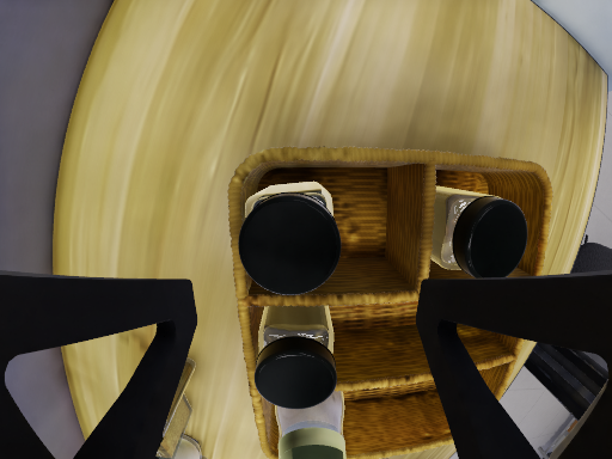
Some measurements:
Query: I'd like to know which is nearer the camera: the surface at x=445, y=420 or the surface at x=300, y=250.
A. the surface at x=300, y=250 B. the surface at x=445, y=420
Result: A
Query: What's the straight distance from the surface at x=445, y=420 over to the surface at x=251, y=124?
A. 10.8 centimetres B. 6.2 centimetres C. 18.8 centimetres D. 32.7 centimetres
Result: D
Query: Report the depth value at the surface at x=369, y=98.
A. 82.3 centimetres B. 10.3 centimetres C. 41.2 centimetres D. 20.6 centimetres
Result: D
Query: How far from the camera would you say the surface at x=537, y=175 is?
A. 30.3 centimetres B. 14.3 centimetres
Result: B
Query: I want to know how far the surface at x=410, y=153 is from the camera.
A. 13.6 centimetres B. 20.9 centimetres C. 32.3 centimetres
Result: A
Query: Camera-to-surface at x=251, y=124 range?
A. 33.6 centimetres B. 20.9 centimetres
Result: B
